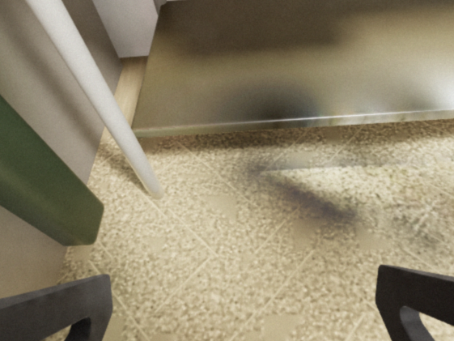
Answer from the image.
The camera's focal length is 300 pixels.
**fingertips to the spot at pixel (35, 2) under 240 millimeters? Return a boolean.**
False

